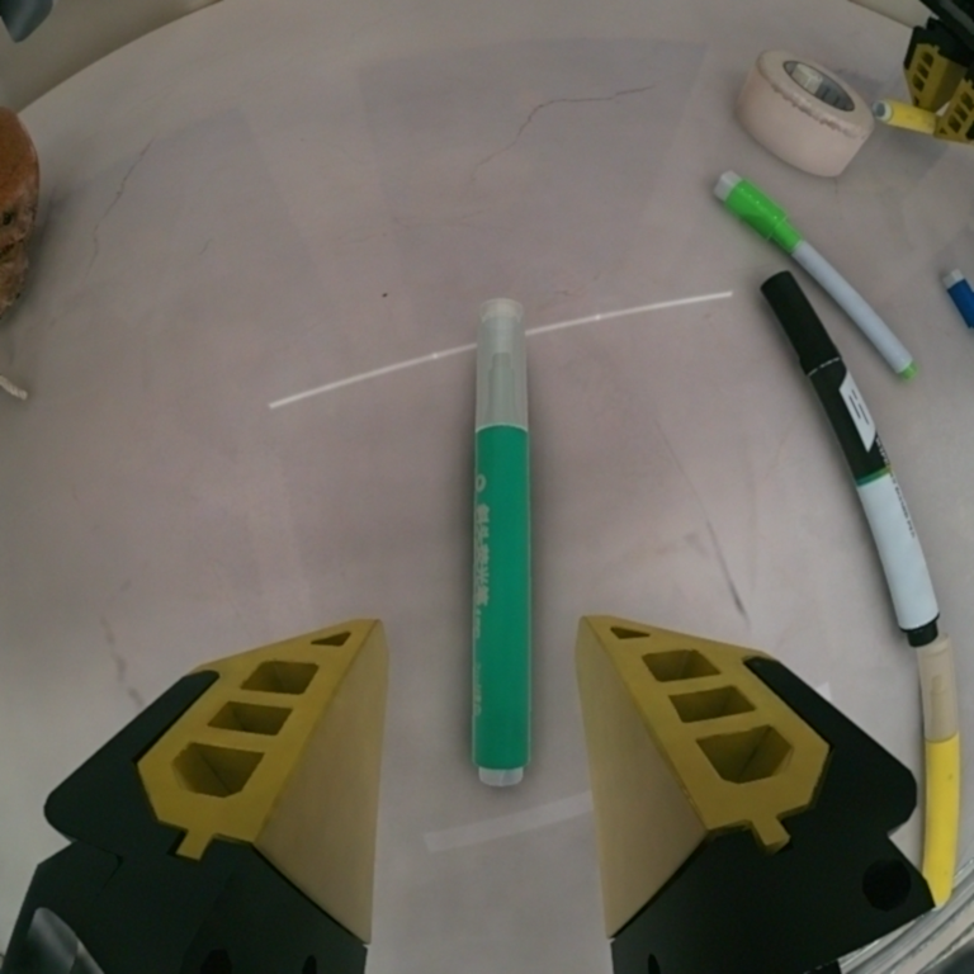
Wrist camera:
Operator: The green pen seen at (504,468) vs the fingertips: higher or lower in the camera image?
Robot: higher
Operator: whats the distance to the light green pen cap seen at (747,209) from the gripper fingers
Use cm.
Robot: about 19.2 cm
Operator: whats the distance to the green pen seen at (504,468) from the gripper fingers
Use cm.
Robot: about 4.8 cm
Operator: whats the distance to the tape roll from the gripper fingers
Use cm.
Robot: about 26.4 cm
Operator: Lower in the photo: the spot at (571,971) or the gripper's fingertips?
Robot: the spot at (571,971)
